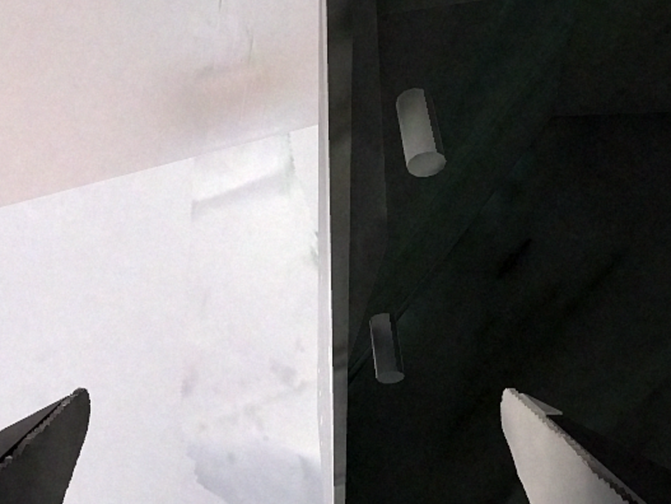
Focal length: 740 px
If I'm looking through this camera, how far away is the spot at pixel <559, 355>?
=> The camera sees the spot at pixel <559, 355> at a depth of 19.8 in.
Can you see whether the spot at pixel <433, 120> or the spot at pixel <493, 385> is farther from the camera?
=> Between the spot at pixel <433, 120> and the spot at pixel <493, 385>, the object deeper in the scene is the spot at pixel <493, 385>.
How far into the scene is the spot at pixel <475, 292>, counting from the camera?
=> From the lens, the spot at pixel <475, 292> is about 20.5 in away.
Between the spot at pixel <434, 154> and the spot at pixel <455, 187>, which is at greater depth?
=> Between the spot at pixel <434, 154> and the spot at pixel <455, 187>, the more distant from the lens is the spot at pixel <455, 187>.
